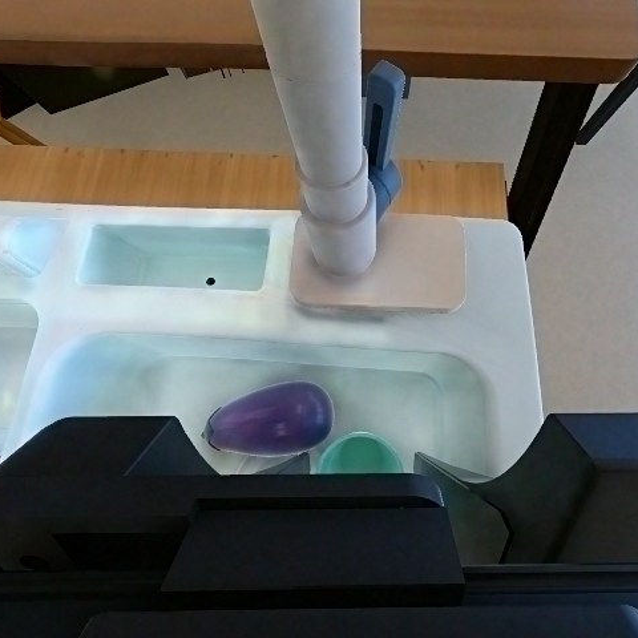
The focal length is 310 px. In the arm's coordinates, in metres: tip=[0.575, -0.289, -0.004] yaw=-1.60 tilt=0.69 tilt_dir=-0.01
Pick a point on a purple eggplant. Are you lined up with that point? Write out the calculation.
Purple eggplant: pixel (301, 410)
Going straight down, the gripper lands at: (362, 446)
Offset right in the image: about -0.031 m
Offset up in the image: about 0.023 m
Image right, in the arm's axes = (cos(yaw), sin(yaw)) = (cos(-1.60), sin(-1.60)) = (-0.029, -1.000)
Image up, in the arm's axes = (-sin(yaw), cos(yaw)) = (1.000, -0.029)
Move = offset right * image right + offset up * image up = -0.031 * (-0.029, -1.000) + 0.023 * (1.000, -0.029) = (0.024, 0.030) m
Goal = tip + move = (0.575, -0.289) + (0.024, 0.030) = (0.599, -0.259) m
Length of the move = sqrt(0.024^2 + 0.030^2) = 0.038 m
Lined up (within 0.02 m)? 0.038 >= 0.02, so no
